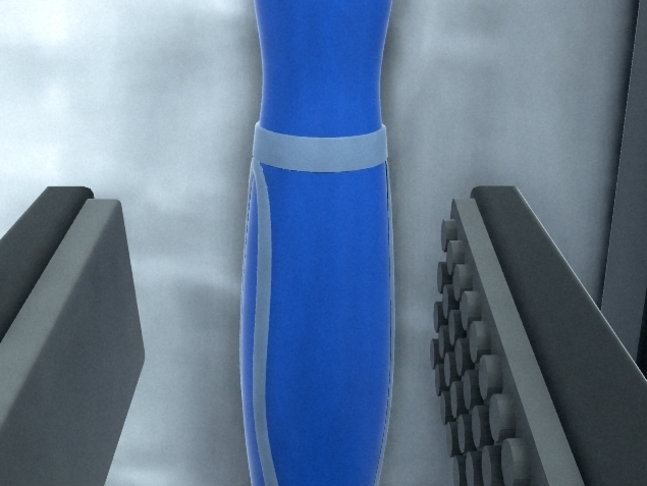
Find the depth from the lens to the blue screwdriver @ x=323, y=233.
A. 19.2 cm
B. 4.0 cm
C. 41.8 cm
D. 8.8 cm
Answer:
D
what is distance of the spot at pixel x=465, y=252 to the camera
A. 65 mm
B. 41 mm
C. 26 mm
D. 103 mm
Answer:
A
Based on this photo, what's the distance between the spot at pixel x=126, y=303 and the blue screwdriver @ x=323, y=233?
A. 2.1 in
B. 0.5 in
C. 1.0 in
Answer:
C
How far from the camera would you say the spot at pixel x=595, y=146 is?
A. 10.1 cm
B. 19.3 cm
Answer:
A
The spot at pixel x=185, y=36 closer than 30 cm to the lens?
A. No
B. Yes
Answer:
B
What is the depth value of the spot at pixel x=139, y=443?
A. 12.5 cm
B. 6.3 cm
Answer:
A
